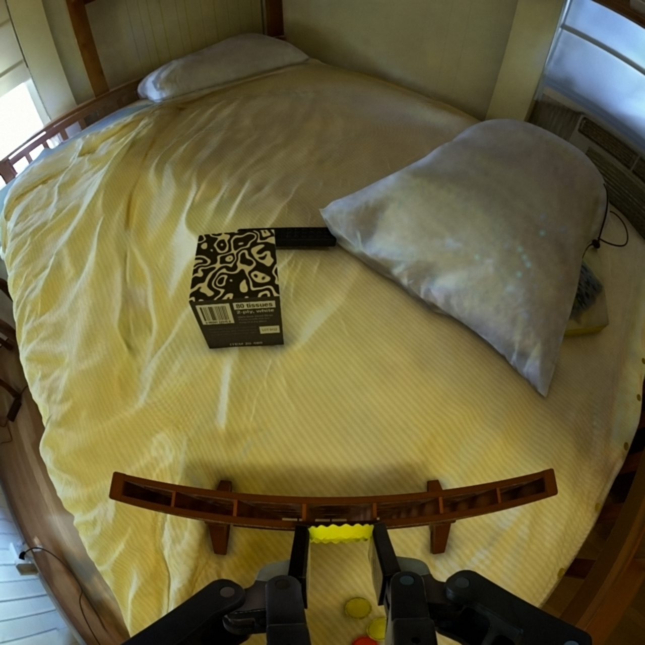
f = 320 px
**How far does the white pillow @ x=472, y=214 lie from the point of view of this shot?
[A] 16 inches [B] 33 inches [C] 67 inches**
[A]

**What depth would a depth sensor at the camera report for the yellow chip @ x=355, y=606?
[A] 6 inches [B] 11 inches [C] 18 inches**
[B]

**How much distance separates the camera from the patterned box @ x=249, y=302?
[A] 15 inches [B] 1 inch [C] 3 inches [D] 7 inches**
[A]

